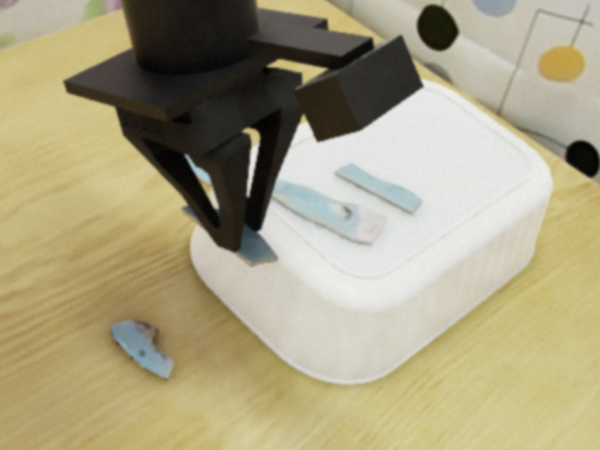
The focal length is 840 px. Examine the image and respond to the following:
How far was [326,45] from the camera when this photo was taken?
12.65 inches

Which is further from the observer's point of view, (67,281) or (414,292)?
(67,281)

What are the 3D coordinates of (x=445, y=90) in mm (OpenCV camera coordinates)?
(108, -99, 623)

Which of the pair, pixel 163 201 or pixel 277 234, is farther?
pixel 163 201

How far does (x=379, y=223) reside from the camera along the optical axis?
0.50 meters

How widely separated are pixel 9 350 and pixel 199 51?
22.2 cm

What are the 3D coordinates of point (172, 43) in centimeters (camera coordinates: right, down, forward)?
(-5.2, -7.4, 34.7)

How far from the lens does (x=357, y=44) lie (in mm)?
318

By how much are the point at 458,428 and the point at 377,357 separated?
0.211ft

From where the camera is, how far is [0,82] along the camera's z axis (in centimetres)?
63.0

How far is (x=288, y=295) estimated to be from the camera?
48.4 cm

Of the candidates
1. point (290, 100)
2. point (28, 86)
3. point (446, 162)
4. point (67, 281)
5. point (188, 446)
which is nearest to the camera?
point (290, 100)

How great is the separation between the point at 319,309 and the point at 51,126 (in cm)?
26.1

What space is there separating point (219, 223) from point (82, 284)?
13.8cm

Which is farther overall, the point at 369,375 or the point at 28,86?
the point at 28,86

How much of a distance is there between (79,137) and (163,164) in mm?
228

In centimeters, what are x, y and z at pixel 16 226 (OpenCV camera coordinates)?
(-17.9, 0.1, 53.6)

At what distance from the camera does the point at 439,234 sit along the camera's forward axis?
19.99 inches

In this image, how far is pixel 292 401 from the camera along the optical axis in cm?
48.4

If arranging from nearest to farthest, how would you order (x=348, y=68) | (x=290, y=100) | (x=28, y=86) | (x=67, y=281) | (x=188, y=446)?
(x=348, y=68) < (x=290, y=100) < (x=188, y=446) < (x=67, y=281) < (x=28, y=86)

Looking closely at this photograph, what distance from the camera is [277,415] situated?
0.48 meters

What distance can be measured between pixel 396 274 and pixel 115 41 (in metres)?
0.35

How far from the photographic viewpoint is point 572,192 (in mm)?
679
